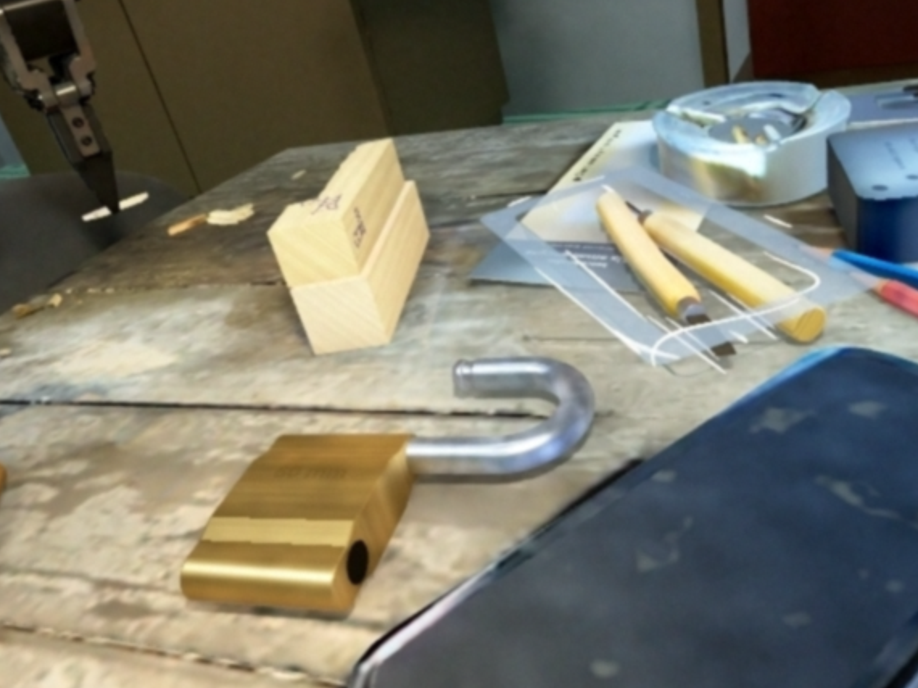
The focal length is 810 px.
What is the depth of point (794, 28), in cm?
115.1
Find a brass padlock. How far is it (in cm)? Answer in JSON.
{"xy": [306, 558], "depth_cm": 20.6}
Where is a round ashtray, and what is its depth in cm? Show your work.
Position in the image: (754, 165)
Opposite edges: (658, 144), (825, 144)
Size in pixels = 825 − 658 = 167 px
True size ≈ 7.4 cm
Distance = focal length × true size / size in pixels = 810 × 7.4 / 167 = 35.9 cm
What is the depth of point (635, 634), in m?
0.172
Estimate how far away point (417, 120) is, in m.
1.363
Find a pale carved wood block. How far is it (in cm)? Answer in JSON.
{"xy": [368, 187], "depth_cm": 34.4}
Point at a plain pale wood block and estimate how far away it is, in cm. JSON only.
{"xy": [340, 326], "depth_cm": 32.6}
